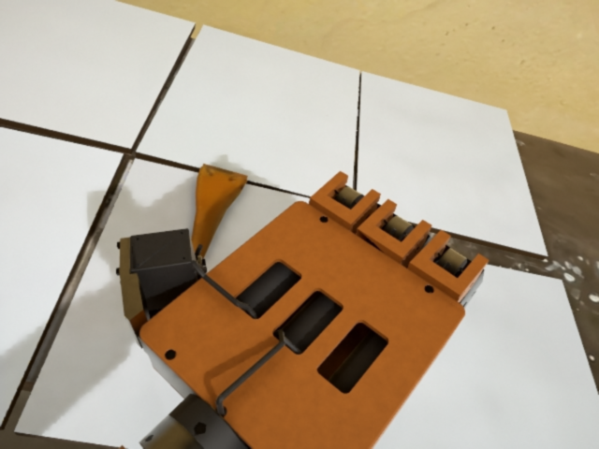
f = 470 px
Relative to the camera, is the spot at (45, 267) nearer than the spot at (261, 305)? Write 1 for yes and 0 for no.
0
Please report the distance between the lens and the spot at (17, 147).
49.3 cm, roughly.
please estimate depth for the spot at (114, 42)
Its depth is about 63.5 cm.
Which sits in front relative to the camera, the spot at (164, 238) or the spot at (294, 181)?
The closer one is the spot at (164, 238).
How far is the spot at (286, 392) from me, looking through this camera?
The spot at (286, 392) sits about 21.0 cm away.
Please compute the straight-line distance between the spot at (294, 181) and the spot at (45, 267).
They're about 27.9 cm apart.
